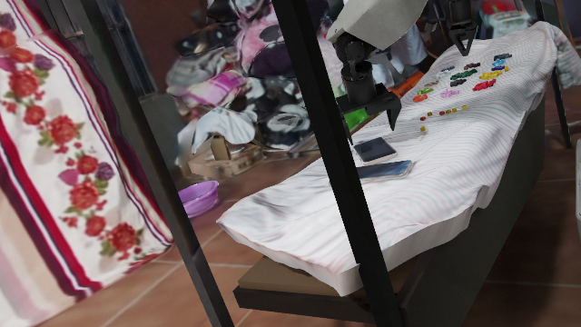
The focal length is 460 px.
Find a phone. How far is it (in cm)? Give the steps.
Position in the image: (365, 152)
Edge pixels: (357, 157), (391, 145)
Apparent size = √((391 − 357)² + (157 − 145)²) = 36 px
True size ≈ 7.6 cm
Distance = focal length × true size / apparent size = 460 × 7.6 / 36 = 97.1 cm
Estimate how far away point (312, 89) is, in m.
0.493
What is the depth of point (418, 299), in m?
0.622
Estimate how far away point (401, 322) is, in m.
0.592
